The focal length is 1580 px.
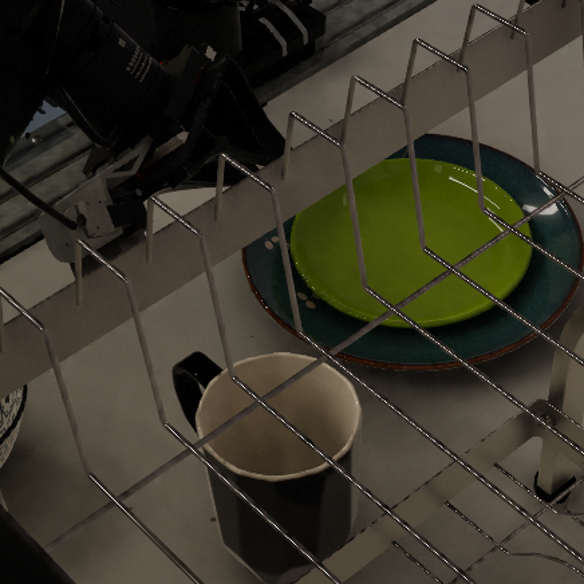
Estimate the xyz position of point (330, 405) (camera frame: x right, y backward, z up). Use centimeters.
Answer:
(2.0, -83.3, -6.0)

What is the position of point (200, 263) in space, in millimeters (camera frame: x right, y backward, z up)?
(-31, -538, 10)

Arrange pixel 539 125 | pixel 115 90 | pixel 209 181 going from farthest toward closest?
1. pixel 539 125
2. pixel 209 181
3. pixel 115 90

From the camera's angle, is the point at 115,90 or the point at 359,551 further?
the point at 115,90

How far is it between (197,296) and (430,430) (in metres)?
0.183

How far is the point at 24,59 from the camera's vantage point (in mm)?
843

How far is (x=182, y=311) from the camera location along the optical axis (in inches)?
39.60

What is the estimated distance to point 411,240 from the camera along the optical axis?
3.344ft

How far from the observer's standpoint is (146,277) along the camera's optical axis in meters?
0.522

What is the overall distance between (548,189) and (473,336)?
131mm

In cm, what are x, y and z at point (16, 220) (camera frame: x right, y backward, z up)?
(-18.7, -107.0, 4.9)

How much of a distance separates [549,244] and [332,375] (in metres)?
0.246

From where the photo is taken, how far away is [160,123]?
876 mm

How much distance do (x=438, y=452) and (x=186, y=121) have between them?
0.240 m

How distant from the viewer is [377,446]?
923mm

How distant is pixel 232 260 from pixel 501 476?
0.242 m

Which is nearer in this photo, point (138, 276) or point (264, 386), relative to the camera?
point (138, 276)

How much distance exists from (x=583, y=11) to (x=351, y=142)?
0.307 ft

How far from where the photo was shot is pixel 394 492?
89.9 centimetres

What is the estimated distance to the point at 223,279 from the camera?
1025mm

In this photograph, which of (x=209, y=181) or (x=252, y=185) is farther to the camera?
(x=209, y=181)

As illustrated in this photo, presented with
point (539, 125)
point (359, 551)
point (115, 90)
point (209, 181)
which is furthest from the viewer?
point (539, 125)

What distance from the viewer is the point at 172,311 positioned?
1.006 m
